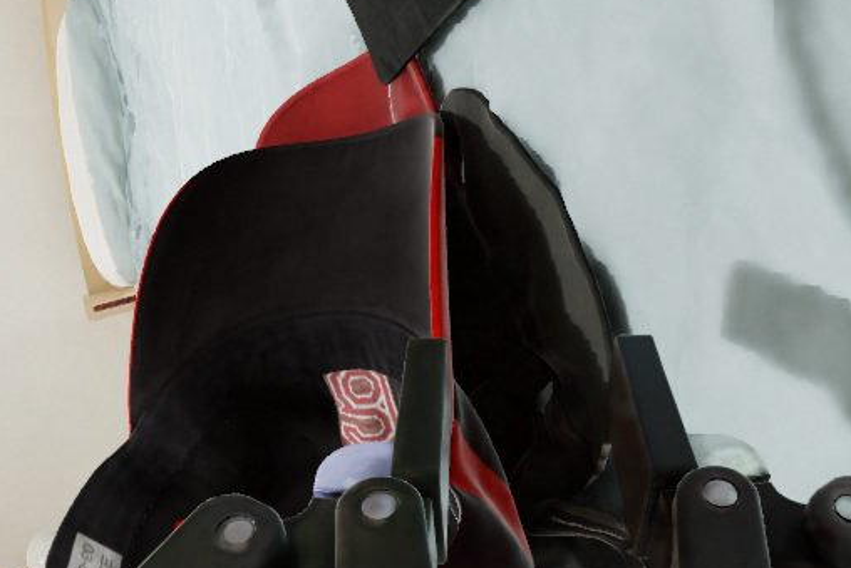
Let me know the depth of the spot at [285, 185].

About 274 millimeters

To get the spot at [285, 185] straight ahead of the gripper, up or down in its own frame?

Down

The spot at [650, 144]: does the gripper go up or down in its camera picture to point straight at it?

Up

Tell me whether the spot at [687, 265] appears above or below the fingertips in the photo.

Above

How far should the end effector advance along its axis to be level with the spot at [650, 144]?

About 60 millimeters

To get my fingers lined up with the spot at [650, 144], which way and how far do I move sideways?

35 millimeters right

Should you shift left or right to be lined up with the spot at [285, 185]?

Left

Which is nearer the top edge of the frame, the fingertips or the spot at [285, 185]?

The spot at [285, 185]

